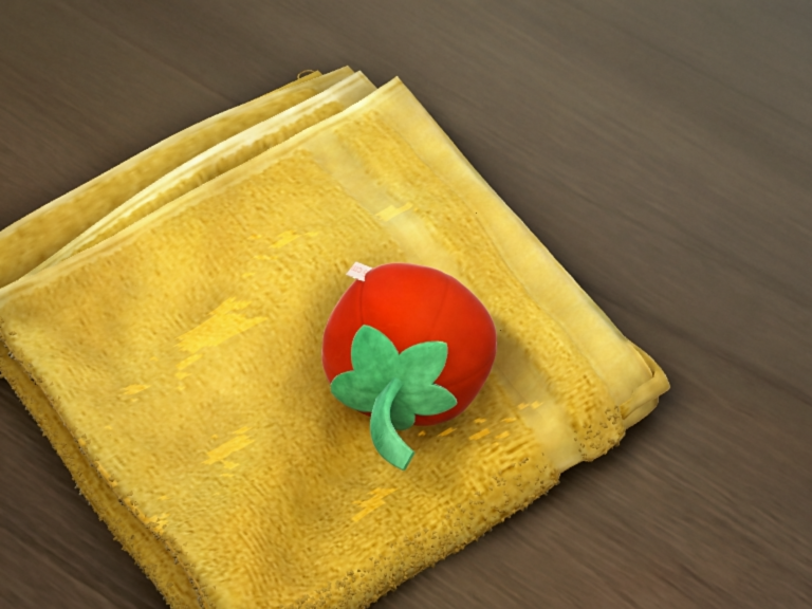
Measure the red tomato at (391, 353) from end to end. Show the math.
True size: about 5.4 cm
Edge pixels: (342, 403), (462, 284)
Size in the image = sqrt((462 - 342)^2 + (403 - 284)^2) = 169 px
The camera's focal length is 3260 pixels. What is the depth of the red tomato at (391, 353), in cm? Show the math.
Distance = focal length * true size / size in the image = 3260 * 5.4 / 169 = 104.2 cm
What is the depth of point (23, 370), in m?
1.075
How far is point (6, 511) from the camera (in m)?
1.057
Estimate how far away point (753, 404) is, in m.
1.086
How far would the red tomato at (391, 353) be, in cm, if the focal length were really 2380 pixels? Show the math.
Distance = focal length * true size / size in the image = 2380 * 5.4 / 169 = 76.0 cm
